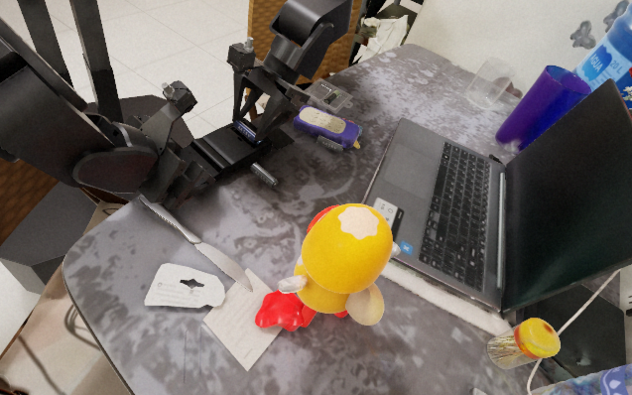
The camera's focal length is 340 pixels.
camera to the purple toy phone at (x=310, y=122) distance pls
Measured from the camera, the purple toy phone at (x=310, y=122) is 63.0 cm away.
What's the distance to the yellow duck toy at (x=359, y=242) from the camera position?
The distance from the camera to the yellow duck toy at (x=359, y=242) comes out to 27.6 cm.
Could you estimate how far the white packaging card at (x=180, y=293) is from the camera?
The z-distance from the camera to the white packaging card at (x=180, y=293) is 39.5 cm.
In this image, is the point at (x=498, y=118) over 51 cm away from the camera?
yep
What's the distance from my viewpoint to the white paper sheet at (x=233, y=315)?
The distance from the camera to the white paper sheet at (x=233, y=315) comes out to 40.0 cm.
What distance separates the grey laptop at (x=550, y=203) from the camera?
The grey laptop at (x=550, y=203) appears at a camera distance of 52.0 cm.
